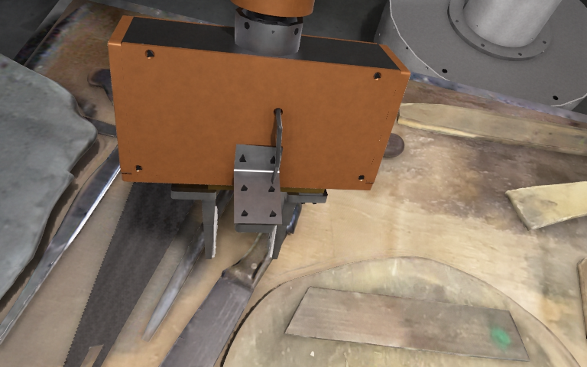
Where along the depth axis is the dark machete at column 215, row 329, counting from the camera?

0.495 metres

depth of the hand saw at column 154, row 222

0.548 metres

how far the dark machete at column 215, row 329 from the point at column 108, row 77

0.407 metres

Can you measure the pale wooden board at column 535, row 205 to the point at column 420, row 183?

0.168 metres

